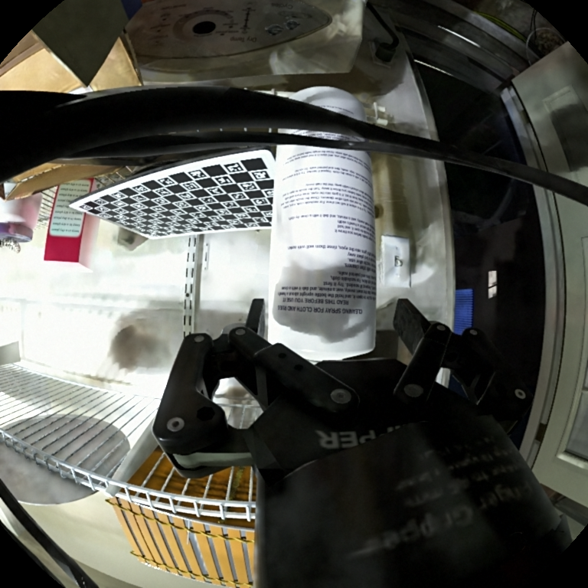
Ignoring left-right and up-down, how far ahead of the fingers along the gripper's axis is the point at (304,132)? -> 3.8 centimetres
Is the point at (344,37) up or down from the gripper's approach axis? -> Up
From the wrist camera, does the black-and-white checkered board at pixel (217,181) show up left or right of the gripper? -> Left
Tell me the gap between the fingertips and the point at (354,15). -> 43.9 centimetres
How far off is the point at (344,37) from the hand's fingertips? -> 39.4 centimetres
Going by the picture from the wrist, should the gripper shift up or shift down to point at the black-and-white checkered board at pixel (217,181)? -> Up
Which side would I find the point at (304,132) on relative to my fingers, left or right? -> Left
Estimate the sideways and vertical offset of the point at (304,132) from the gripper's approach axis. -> Left: 1.6 centimetres and up: 11.7 centimetres
